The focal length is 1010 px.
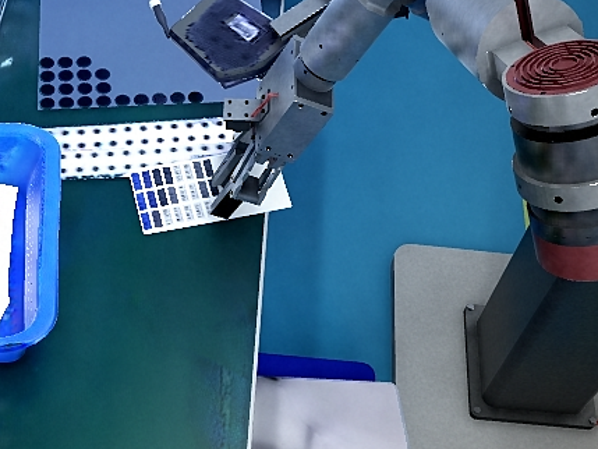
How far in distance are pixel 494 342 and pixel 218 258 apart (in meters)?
0.610

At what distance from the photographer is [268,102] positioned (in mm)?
939

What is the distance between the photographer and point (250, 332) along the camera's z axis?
3.268 feet

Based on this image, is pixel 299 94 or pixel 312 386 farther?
pixel 312 386

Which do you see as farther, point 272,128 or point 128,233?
point 128,233

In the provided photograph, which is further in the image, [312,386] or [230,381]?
[312,386]

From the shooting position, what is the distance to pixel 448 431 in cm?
151.6

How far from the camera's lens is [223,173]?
1.053m

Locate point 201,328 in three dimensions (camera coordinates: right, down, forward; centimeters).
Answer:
(-9.6, 10.2, 99.2)

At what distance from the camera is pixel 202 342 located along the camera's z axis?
3.228 feet

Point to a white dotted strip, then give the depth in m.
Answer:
(109, 156), 1.094 m

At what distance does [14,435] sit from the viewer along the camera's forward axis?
2.985 ft

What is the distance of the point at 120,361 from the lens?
0.962 m

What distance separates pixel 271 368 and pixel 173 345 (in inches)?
16.04

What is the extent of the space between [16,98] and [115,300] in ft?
0.938

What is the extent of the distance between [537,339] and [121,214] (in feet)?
1.993

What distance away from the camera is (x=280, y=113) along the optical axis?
35.63 inches

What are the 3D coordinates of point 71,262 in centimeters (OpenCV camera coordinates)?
(-22.9, 3.9, 101.7)
